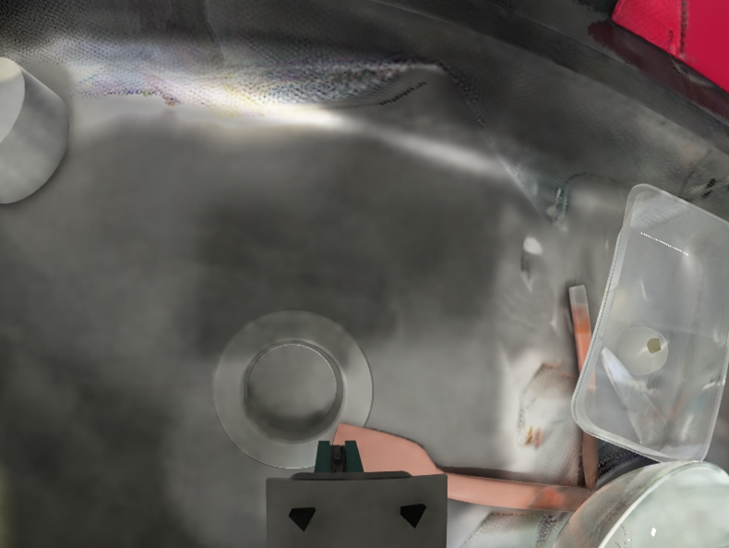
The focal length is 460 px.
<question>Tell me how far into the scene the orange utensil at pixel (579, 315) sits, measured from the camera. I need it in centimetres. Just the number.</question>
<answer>26.1</answer>
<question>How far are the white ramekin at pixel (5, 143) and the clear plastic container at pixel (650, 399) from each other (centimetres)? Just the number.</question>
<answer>39.5</answer>
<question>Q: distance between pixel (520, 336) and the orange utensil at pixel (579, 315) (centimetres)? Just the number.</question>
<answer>4.1</answer>
